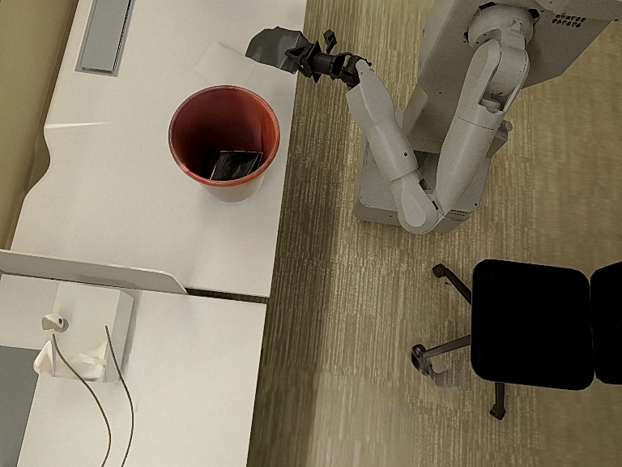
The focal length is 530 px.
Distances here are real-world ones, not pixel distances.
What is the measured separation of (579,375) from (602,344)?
16.4 cm

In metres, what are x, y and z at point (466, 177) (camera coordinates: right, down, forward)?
(0.406, -0.147, 1.375)

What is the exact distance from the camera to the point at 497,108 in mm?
1323

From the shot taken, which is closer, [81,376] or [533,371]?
[81,376]

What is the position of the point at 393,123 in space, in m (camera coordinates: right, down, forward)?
(0.224, -0.300, 1.434)

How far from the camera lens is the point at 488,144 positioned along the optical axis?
4.431 ft

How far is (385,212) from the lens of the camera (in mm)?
2314

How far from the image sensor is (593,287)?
1922 mm

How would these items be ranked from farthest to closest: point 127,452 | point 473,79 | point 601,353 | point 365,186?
point 365,186 > point 601,353 > point 127,452 > point 473,79

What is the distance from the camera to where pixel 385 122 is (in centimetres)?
142.7

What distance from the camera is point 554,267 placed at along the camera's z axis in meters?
2.037

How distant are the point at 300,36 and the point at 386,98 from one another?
327 millimetres

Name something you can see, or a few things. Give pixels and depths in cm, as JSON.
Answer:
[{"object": "red wastebasket", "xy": [191, 150], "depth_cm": 159.5}, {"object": "dark grey crumpled sheet", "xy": [278, 41], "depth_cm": 154.3}, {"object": "grey cable flap lid", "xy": [108, 34], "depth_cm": 183.1}, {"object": "swivel chair", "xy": [551, 313], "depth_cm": 197.2}]

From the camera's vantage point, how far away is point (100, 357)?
1388 mm

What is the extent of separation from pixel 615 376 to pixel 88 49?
2101 millimetres

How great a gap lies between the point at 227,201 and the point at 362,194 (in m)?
0.798

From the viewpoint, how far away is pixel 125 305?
1.502 m

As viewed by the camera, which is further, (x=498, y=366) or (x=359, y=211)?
(x=359, y=211)
